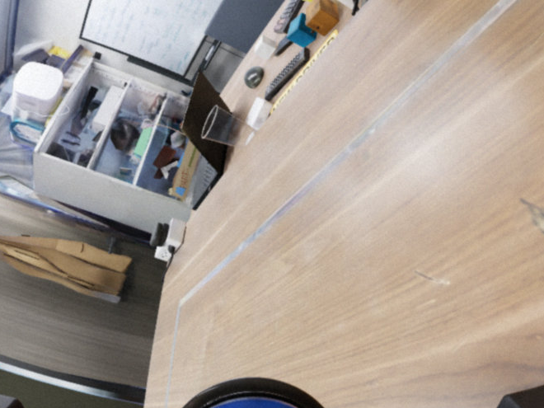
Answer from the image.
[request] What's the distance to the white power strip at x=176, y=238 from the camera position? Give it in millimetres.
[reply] 988 millimeters
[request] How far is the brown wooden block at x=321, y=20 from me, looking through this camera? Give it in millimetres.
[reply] 720 millimeters
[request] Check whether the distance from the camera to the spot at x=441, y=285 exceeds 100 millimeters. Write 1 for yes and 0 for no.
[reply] 1
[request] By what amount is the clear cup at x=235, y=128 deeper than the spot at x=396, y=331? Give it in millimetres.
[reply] 615 millimeters
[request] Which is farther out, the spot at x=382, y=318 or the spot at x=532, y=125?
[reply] the spot at x=382, y=318
